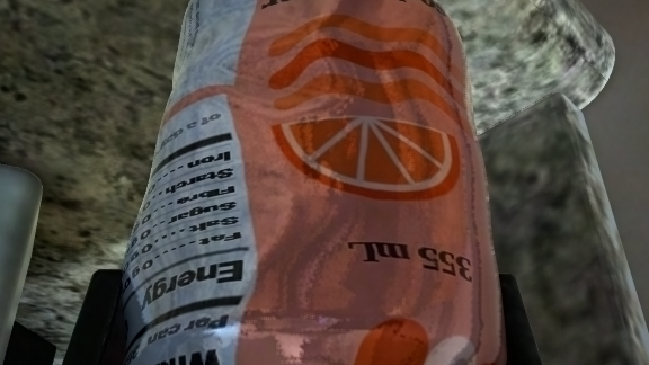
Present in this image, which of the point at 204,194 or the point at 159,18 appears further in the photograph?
the point at 159,18

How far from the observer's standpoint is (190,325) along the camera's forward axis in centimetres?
10.9

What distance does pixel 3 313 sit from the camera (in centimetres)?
24.6

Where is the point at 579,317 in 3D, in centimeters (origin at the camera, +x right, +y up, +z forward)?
(7.1, -3.8, 20.6)

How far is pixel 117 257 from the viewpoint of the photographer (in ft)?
1.091

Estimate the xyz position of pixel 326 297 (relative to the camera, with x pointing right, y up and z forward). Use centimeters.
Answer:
(0.0, -1.7, 10.8)

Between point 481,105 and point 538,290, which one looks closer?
point 538,290

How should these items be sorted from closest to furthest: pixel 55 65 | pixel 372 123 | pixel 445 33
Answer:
pixel 372 123
pixel 445 33
pixel 55 65

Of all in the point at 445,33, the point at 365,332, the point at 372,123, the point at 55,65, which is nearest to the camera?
the point at 365,332

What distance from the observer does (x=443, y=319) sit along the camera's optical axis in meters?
0.110

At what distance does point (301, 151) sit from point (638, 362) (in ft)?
0.383

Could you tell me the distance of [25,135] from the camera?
0.867ft

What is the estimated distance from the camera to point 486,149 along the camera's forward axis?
0.260m

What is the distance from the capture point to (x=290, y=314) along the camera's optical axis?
0.347 ft

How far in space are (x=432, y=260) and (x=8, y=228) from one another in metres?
0.194

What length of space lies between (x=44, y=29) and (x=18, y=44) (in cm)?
1.2

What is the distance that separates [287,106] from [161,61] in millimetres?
113

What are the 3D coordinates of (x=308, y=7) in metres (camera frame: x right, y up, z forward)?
(-0.003, 0.036, 0.149)

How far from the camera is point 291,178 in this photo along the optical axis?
5.00 inches

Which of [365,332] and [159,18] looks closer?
[365,332]

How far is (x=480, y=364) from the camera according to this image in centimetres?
11.4

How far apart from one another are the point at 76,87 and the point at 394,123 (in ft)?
0.492

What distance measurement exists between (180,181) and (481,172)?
56 mm
